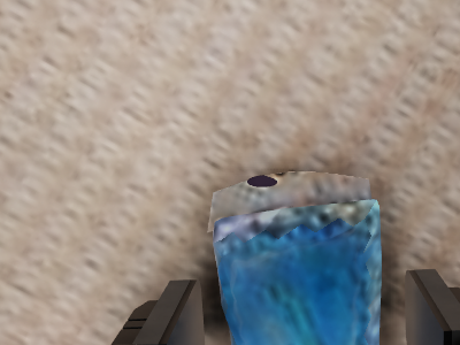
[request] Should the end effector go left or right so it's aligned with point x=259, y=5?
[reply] Left, as far as I can tell.
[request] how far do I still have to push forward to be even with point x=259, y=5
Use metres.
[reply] 0.010 m in the pointing direction.
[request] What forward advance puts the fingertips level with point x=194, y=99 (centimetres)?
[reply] 1.1 cm in the pointing direction.
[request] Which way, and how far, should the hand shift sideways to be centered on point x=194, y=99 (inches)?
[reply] 1.1 in left to line up with point x=194, y=99.
